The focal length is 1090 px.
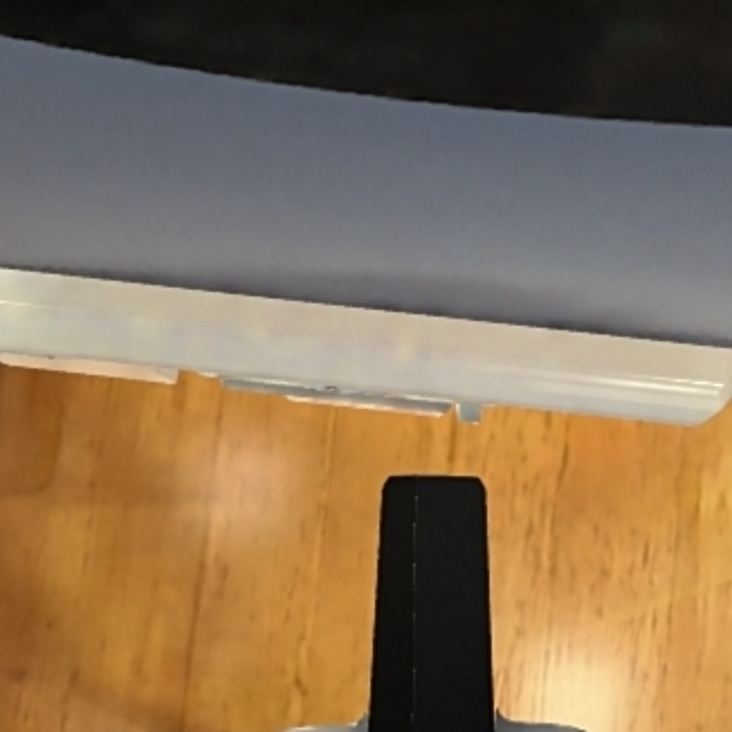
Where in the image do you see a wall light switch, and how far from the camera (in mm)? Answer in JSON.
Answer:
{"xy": [158, 324], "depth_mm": 94}

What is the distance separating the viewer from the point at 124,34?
39.9cm

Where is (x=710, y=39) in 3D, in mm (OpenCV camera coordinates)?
(106, -100, 320)

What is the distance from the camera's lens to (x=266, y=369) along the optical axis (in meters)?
0.10

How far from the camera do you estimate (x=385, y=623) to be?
0.11m

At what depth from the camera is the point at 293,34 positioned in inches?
14.64

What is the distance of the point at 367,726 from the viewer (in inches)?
4.17

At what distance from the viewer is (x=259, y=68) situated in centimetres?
42.5

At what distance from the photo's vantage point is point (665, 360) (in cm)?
9.1

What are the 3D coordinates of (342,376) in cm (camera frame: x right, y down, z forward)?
(-0.2, 0.1, 9.5)

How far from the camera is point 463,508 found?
11.9 cm
